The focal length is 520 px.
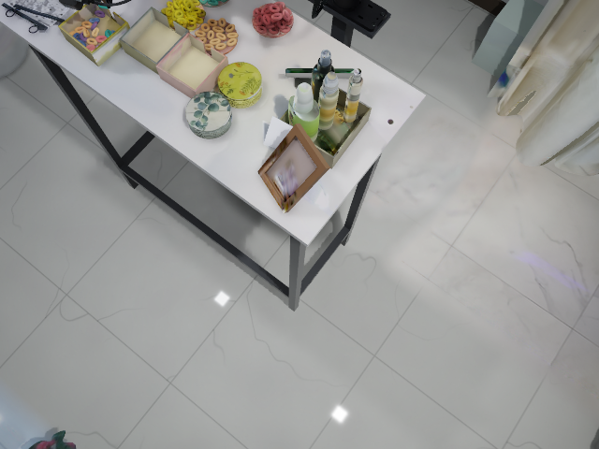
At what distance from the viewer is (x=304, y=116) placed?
1077mm

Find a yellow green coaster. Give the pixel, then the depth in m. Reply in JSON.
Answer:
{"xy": [230, 85], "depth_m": 1.177}

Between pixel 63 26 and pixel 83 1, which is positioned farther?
pixel 63 26

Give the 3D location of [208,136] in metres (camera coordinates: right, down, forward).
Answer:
(-0.203, -0.197, 1.160)

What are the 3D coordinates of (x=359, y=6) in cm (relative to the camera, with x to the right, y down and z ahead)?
(14.5, -52.7, 126.9)

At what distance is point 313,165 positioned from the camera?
3.401ft

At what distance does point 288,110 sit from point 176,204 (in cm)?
110.7

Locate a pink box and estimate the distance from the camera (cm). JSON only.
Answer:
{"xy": [182, 74], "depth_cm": 121.7}

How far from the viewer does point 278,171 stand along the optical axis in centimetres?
110.8

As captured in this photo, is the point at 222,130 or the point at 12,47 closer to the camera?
the point at 222,130

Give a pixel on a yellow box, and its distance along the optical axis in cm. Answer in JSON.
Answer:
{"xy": [65, 27], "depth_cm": 122.0}

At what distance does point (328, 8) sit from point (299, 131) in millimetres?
426

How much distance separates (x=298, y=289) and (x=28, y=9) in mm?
1140

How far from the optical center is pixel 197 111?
1154 mm

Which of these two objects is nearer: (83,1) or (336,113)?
(83,1)

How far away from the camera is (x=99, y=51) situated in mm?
1200

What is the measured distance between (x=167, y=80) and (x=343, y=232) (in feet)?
3.477

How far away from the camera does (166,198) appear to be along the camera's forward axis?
2.109m

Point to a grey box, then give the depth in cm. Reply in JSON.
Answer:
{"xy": [146, 50], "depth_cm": 123.6}

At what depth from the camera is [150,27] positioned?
1257 mm

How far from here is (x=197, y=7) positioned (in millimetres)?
1263

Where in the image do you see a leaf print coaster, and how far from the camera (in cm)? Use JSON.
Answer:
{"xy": [213, 108], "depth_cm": 115.8}
